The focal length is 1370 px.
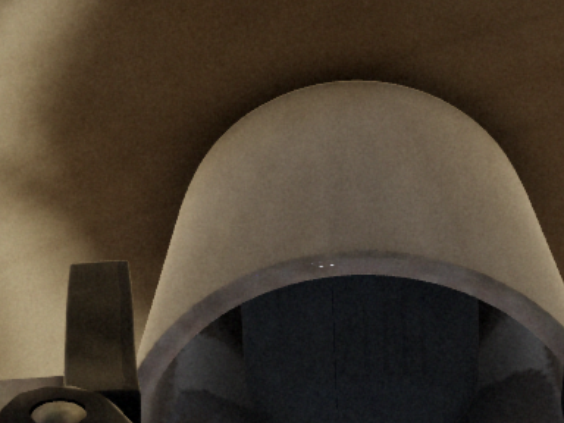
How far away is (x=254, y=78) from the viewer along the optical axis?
10.83 inches

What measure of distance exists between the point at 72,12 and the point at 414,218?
93mm

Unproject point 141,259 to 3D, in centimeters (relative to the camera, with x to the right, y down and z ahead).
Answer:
(-3.0, 1.0, 29.3)

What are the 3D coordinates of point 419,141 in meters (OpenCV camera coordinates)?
(0.024, -0.012, 0.245)

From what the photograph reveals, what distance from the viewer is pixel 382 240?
0.20m

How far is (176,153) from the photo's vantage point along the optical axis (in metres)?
0.28

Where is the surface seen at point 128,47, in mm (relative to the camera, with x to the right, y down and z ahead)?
(-30, -33, 273)

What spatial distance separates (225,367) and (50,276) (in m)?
0.04

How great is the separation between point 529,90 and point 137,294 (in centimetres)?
9.1

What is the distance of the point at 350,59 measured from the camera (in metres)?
0.27

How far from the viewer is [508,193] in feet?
0.81

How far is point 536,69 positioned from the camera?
0.897 ft

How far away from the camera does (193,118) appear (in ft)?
0.92

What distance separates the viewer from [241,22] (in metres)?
0.27

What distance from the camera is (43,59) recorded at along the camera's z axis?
0.27m
